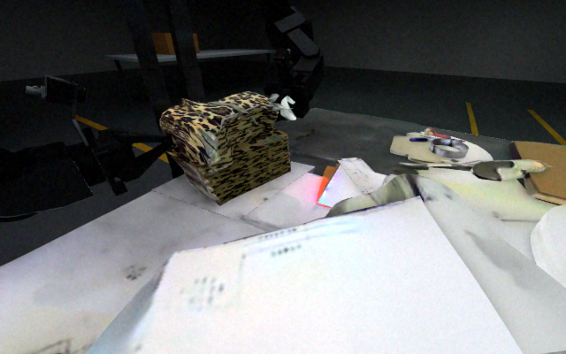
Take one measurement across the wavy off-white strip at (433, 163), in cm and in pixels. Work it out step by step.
Real size ≈ 17.2 cm
Edge pixels: (400, 164), (476, 163)
Size in pixels = √((476 − 400)² + (164 − 163)²) = 76 px
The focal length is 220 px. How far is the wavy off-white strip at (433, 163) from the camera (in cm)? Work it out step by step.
Depth = focal length × real size / size in pixels = 220 × 17.2 / 76 = 49.8 cm
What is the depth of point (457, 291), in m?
0.126
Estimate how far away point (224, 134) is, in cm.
34.6
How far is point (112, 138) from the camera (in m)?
0.279
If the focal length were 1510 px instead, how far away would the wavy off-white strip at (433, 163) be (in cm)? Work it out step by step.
Depth = focal length × real size / size in pixels = 1510 × 17.2 / 76 = 341.7 cm
